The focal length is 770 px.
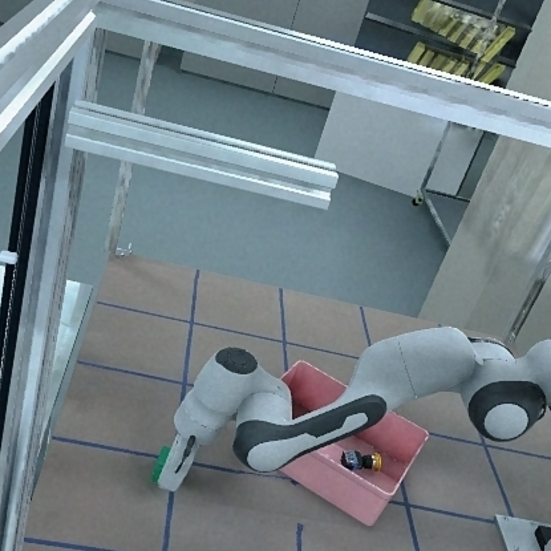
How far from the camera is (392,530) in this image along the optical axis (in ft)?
4.91

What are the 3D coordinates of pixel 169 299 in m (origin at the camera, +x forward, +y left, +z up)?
(1.960, 0.271, -0.061)

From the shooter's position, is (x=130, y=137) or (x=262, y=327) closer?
(x=130, y=137)

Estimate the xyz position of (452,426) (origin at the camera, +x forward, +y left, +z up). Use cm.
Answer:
(183.8, -41.8, -35.9)

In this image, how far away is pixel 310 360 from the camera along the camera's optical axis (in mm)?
1906

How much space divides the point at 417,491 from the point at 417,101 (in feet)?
3.85

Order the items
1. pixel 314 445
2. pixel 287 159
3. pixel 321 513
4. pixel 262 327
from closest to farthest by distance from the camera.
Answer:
pixel 287 159 → pixel 314 445 → pixel 321 513 → pixel 262 327

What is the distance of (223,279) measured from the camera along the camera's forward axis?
2.12 meters

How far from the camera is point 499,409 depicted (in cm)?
121.4

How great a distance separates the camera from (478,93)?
61.0 centimetres

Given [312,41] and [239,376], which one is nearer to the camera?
[312,41]

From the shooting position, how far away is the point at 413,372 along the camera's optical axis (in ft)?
4.12

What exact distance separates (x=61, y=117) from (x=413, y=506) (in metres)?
1.22

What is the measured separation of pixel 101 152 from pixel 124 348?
119.7cm

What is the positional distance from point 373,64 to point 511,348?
179.6cm

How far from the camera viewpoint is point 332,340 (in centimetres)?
201.1

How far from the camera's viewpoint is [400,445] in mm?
1656

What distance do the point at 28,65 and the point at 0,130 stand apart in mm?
43

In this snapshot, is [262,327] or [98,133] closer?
[98,133]

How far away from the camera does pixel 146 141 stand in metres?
0.59

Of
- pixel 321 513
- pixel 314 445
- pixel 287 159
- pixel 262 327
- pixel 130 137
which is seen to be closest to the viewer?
pixel 130 137

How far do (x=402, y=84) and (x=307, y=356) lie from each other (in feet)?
4.44

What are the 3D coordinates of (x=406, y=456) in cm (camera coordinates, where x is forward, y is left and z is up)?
(165.6, -28.1, -38.6)
